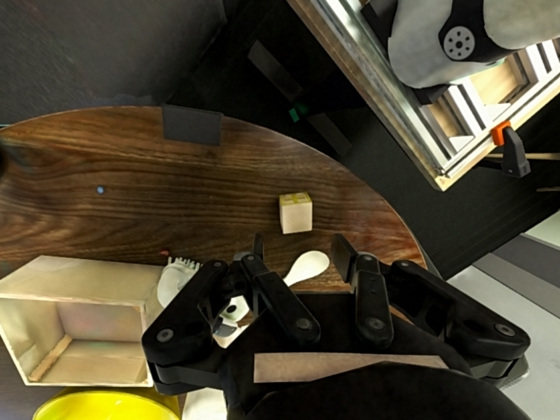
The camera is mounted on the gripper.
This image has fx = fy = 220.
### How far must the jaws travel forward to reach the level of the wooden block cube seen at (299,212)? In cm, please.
4 cm.

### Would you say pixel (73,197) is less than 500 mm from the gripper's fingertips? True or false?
True.

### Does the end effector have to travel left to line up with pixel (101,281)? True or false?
True.

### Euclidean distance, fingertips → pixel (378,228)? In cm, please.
14 cm.

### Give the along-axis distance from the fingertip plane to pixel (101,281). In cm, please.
3 cm.

